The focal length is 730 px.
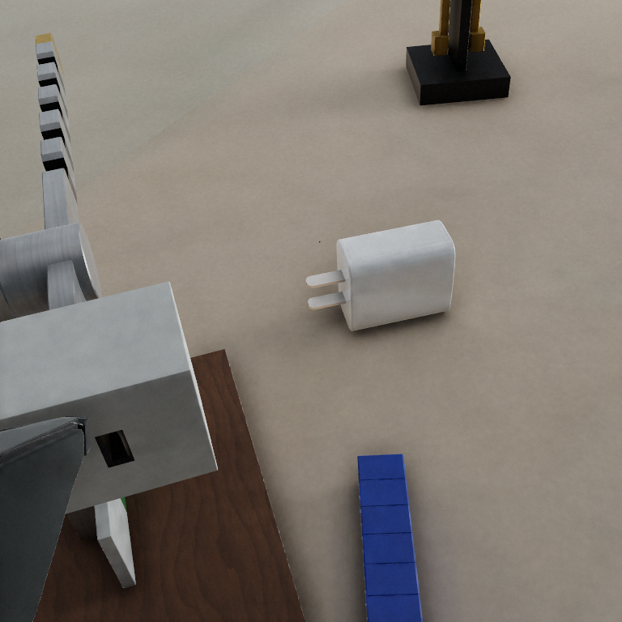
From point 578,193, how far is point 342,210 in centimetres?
12.4

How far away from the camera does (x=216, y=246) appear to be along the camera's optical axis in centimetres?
36.9

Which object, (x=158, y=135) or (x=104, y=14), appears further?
(x=104, y=14)

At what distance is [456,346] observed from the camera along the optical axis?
0.309m

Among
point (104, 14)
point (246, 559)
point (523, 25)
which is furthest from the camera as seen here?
point (104, 14)

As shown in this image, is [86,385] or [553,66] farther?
[553,66]

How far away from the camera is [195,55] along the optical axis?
528mm

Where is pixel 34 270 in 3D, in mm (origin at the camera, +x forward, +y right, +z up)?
(169, -64, 9)

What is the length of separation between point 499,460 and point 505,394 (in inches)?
1.25

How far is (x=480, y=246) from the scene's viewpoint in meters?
0.355

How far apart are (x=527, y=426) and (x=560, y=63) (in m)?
0.310

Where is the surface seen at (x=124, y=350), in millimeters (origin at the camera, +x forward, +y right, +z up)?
(135, -35, -7)

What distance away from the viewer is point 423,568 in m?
0.239

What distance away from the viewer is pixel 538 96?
0.457m

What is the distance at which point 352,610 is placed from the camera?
0.230 metres

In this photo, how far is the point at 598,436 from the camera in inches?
10.68

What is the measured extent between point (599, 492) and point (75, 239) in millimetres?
194
